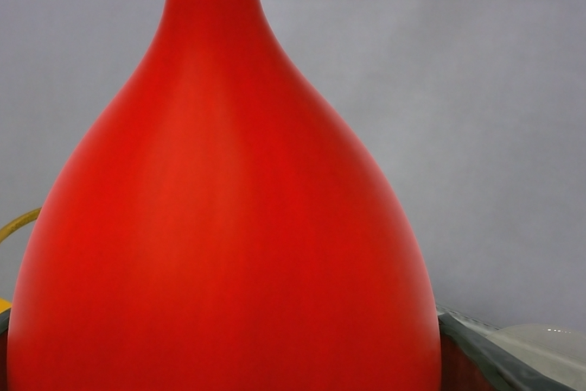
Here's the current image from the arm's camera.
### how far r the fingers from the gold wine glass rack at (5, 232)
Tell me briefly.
About 18.0 centimetres from the gold wine glass rack at (5, 232).

